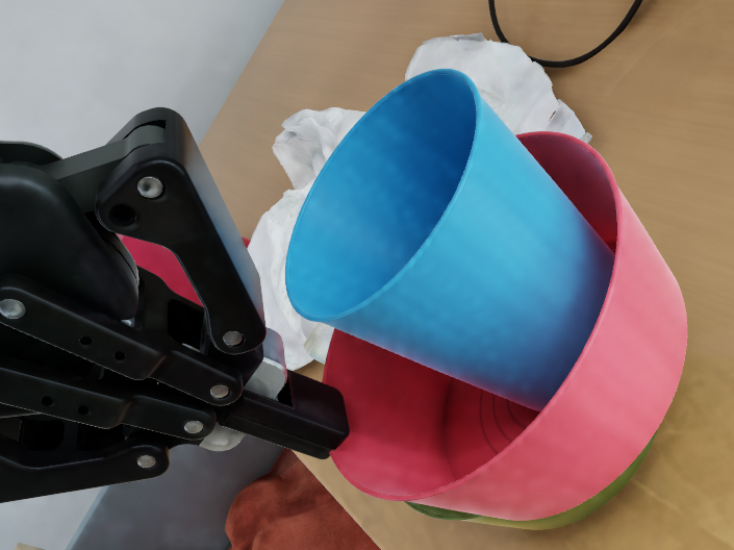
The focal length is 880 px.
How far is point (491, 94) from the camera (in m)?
0.492
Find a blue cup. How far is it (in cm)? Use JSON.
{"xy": [415, 190], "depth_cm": 27.0}
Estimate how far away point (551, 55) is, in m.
0.469
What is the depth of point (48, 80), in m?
0.797
